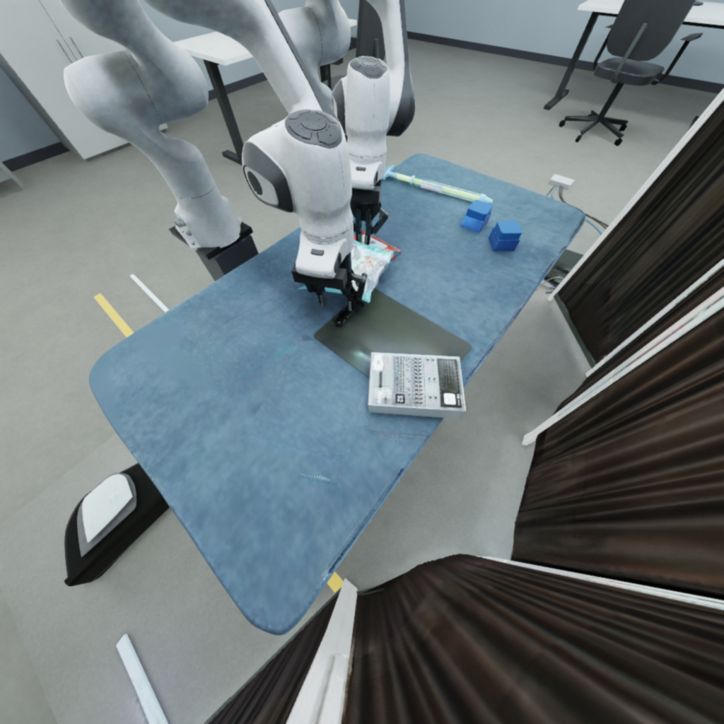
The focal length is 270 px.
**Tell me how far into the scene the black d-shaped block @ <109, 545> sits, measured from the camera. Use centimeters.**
About 96.7 cm.

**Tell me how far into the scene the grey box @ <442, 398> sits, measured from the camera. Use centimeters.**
About 52.5 cm.

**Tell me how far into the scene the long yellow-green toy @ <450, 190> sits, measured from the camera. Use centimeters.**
About 93.9 cm.

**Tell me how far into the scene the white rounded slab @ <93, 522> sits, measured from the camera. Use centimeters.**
About 95.0 cm.

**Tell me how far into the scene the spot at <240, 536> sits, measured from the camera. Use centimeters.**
About 45.6 cm.

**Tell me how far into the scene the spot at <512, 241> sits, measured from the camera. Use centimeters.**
About 78.0 cm.

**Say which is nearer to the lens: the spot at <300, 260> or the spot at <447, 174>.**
The spot at <300, 260>.

